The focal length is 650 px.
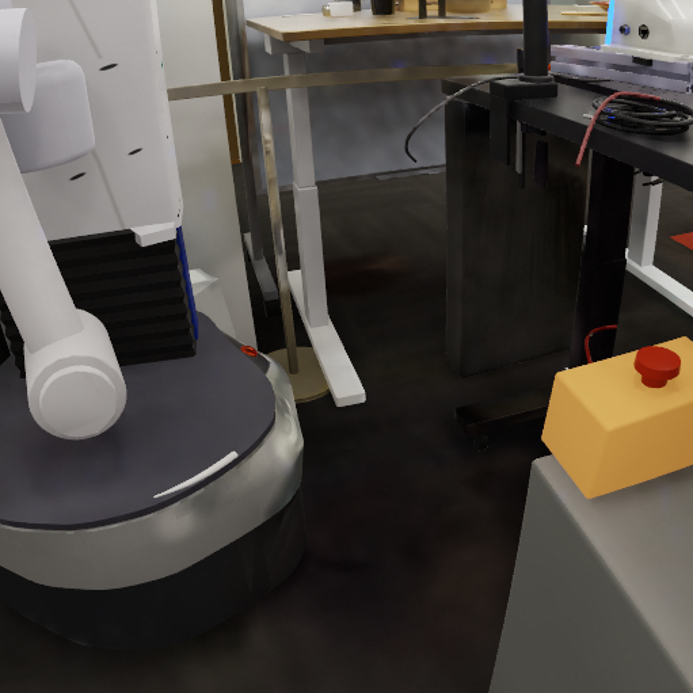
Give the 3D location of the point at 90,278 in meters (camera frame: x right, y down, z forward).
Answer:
(-0.397, -0.099, 0.957)

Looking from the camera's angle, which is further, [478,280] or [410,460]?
[478,280]

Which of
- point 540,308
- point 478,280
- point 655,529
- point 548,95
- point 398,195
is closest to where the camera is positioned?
point 655,529

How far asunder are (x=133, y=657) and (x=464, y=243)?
3.400 ft

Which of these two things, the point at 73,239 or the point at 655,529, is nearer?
the point at 655,529

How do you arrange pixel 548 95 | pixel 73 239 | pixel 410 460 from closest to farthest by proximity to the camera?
1. pixel 548 95
2. pixel 73 239
3. pixel 410 460

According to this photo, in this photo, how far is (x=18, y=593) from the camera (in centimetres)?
88.1

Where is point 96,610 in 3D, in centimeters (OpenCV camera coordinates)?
(-35.3, 38.8, 84.6)

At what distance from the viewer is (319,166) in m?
1.966

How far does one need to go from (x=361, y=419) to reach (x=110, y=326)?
64.3 cm

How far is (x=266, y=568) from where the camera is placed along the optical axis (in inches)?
38.45

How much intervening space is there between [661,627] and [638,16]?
2.753 feet

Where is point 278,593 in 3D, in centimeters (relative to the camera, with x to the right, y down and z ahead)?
(-11.2, 41.9, 105.2)

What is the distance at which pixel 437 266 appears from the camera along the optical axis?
213.6cm

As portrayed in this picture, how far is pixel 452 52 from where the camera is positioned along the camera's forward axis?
190.2 cm

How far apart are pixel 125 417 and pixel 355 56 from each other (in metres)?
1.383

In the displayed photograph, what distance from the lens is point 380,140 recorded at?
1979 mm

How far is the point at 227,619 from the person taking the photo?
100.7 cm

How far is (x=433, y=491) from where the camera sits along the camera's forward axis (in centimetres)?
124.4

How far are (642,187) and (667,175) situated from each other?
1.457m

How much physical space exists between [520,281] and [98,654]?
3.821ft

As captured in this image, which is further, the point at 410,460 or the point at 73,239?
the point at 410,460

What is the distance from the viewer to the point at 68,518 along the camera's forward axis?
744 millimetres
